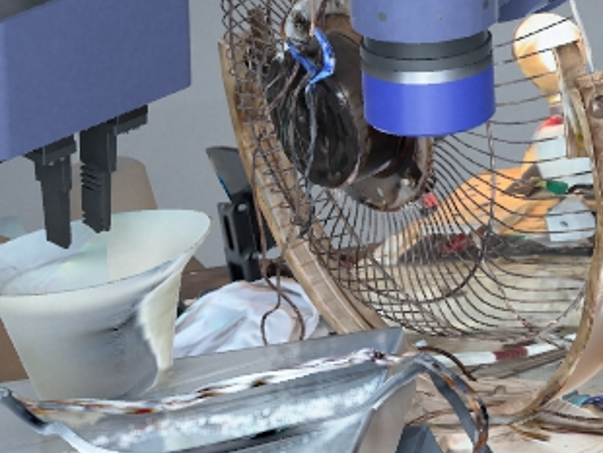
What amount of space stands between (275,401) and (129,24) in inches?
8.94

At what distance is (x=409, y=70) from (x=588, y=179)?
124.9 cm

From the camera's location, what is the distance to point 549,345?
336.6 centimetres

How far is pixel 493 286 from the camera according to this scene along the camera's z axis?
3.432 m

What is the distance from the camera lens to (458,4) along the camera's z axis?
7.672 ft

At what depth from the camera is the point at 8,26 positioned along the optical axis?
2.628 metres

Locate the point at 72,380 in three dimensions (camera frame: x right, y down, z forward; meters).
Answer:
(-0.129, 0.087, 2.722)

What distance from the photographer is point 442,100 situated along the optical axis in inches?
92.76

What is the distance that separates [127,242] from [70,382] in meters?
0.122

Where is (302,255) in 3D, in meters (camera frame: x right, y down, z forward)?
(0.001, 0.019, 3.147)

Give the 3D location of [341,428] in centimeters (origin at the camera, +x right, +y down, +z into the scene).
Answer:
(2.2, 10.9, 259.8)

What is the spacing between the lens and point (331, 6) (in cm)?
295.8

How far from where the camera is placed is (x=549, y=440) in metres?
2.987

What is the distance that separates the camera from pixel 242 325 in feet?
11.222

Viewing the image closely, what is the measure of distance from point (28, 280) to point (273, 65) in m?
0.251

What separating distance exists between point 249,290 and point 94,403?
2.539 ft

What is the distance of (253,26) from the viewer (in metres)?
3.034
